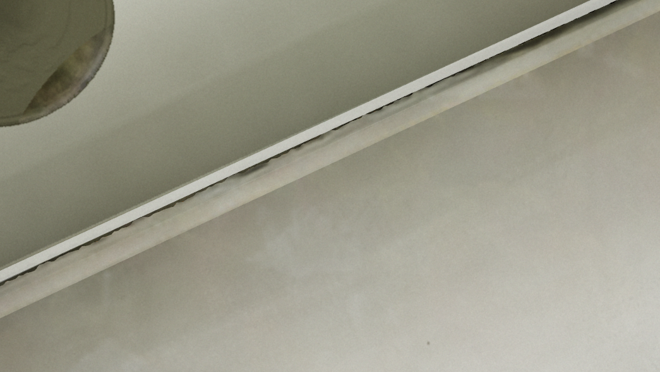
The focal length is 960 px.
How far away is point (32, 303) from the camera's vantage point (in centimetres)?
39.5

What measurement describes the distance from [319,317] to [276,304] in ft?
0.06

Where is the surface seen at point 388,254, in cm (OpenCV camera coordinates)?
(2.4, 2.7, 38.9)

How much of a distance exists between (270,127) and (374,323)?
0.293ft

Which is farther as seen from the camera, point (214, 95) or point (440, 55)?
point (440, 55)

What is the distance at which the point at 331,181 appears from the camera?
40.0cm

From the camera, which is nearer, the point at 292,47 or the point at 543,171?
the point at 292,47

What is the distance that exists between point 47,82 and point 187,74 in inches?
1.82

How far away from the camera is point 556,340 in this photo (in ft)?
1.23

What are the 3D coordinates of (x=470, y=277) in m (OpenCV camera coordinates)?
(0.056, 0.036, 0.384)

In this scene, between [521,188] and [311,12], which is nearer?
[311,12]

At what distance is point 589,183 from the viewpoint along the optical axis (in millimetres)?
391

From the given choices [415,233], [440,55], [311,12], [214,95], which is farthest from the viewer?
[415,233]

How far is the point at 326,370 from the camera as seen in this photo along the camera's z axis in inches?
14.90

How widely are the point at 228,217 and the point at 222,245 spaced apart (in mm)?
12

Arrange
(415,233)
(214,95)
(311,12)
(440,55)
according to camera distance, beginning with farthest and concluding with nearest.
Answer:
(415,233) > (440,55) > (214,95) > (311,12)

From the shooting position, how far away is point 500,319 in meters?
0.38

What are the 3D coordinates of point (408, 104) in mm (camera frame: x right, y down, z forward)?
(32, -33, 391)

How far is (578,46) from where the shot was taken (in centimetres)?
40.5

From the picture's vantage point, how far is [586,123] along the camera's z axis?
398 millimetres

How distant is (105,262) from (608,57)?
0.23m

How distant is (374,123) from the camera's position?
1.279 feet
